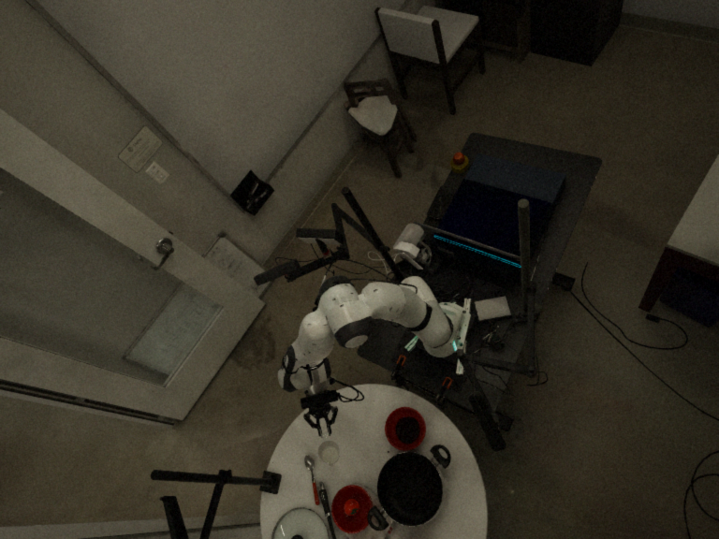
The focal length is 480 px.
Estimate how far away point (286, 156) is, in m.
2.973
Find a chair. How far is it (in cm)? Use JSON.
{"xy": [386, 124], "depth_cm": 301.0}
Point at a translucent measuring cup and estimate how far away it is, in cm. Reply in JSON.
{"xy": [327, 457], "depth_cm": 180.2}
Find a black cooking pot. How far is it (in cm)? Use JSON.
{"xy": [401, 517], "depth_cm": 176.6}
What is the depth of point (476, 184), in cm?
203.5
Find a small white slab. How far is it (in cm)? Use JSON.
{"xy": [501, 311], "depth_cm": 186.2}
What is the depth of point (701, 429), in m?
2.208
